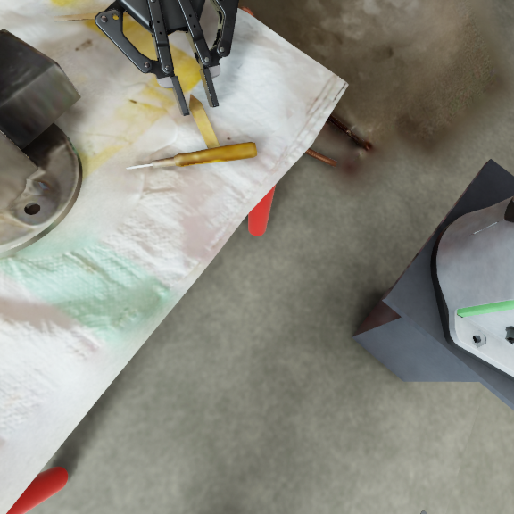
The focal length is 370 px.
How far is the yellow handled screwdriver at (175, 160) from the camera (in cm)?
37.6
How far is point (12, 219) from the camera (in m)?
0.34
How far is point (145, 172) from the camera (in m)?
0.39
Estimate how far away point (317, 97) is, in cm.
44.6
